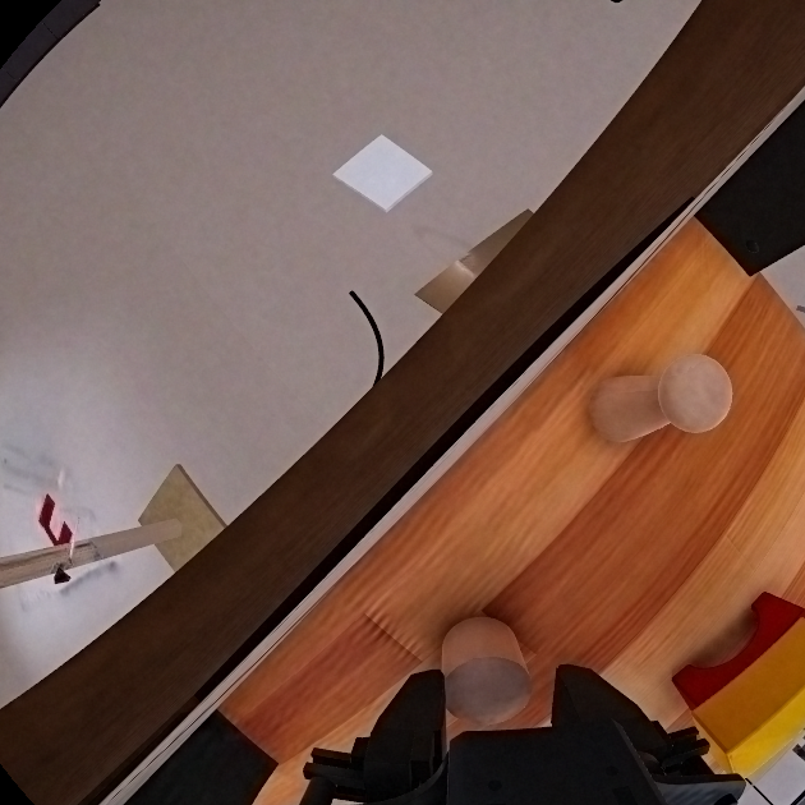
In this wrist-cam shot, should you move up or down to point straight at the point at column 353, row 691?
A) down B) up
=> A) down
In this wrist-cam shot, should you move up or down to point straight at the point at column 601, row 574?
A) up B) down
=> A) up
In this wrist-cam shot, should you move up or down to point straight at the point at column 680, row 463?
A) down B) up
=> B) up
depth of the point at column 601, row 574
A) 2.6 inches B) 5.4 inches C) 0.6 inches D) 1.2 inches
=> B) 5.4 inches
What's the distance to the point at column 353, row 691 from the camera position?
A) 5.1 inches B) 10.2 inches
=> A) 5.1 inches
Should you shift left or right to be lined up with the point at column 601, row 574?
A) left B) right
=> B) right
